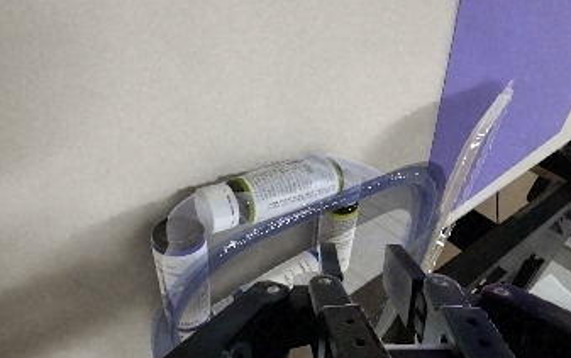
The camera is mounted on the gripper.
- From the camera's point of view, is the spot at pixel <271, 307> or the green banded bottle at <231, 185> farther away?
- The green banded bottle at <231, 185>
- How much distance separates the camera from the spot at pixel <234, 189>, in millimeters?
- About 160 mm
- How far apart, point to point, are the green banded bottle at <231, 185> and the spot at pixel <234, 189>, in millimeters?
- About 3 mm
